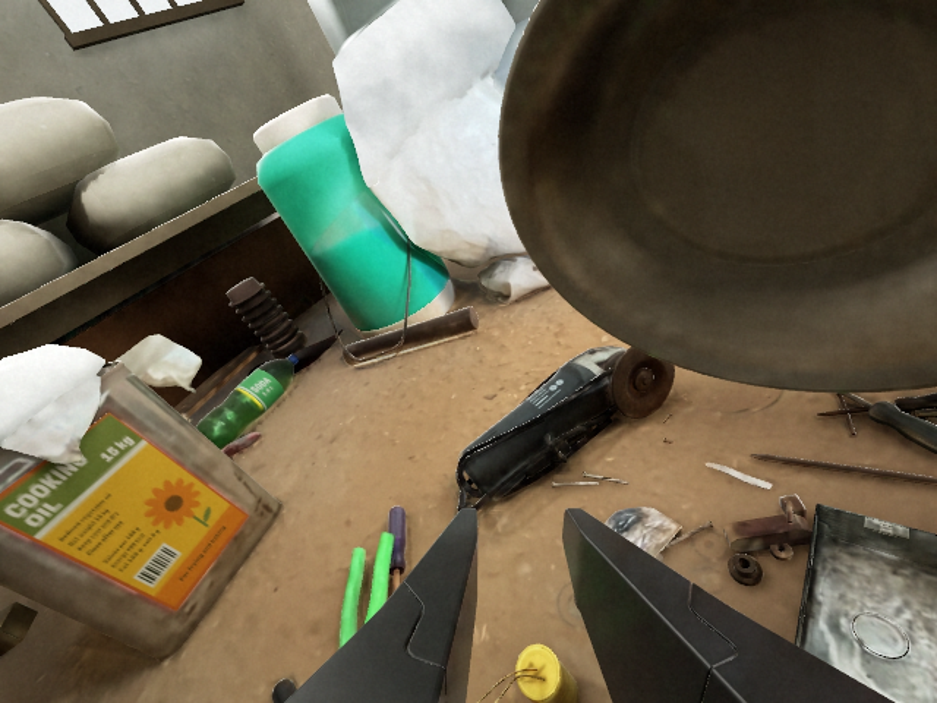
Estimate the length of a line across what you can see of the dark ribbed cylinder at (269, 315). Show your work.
True size: about 10.5 cm
Edges: (252, 329), (281, 306)
Size in pixels = sqrt((281 - 252)^2 + (329 - 306)^2) = 37 px
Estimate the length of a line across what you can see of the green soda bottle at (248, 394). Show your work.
True size: about 8.9 cm
Edges: (238, 384), (265, 411)
Size in pixels = sqrt((265 - 238)^2 + (411 - 384)^2) = 38 px
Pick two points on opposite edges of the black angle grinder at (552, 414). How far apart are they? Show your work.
True size: about 9.5 cm
Edges: (537, 388), (574, 452)
Size in pixels = sqrt((574 - 537)^2 + (452 - 388)^2) = 74 px
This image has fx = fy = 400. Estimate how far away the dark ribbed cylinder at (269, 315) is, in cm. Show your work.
Distance = focal length * true size / size in pixels = 400 * 10.5 / 37 = 113.5 cm
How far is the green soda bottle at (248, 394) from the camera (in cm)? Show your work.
Distance = focal length * true size / size in pixels = 400 * 8.9 / 38 = 93.7 cm
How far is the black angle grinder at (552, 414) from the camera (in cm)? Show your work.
Distance = focal length * true size / size in pixels = 400 * 9.5 / 74 = 51.4 cm
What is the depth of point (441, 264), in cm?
101.2
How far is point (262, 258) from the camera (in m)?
1.458
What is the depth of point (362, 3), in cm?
96.2
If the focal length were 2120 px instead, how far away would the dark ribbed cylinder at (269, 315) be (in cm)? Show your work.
Distance = focal length * true size / size in pixels = 2120 * 10.5 / 37 = 601.6 cm
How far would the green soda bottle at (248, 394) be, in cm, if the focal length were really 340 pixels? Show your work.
Distance = focal length * true size / size in pixels = 340 * 8.9 / 38 = 79.6 cm
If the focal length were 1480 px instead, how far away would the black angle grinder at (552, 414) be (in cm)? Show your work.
Distance = focal length * true size / size in pixels = 1480 * 9.5 / 74 = 190.0 cm
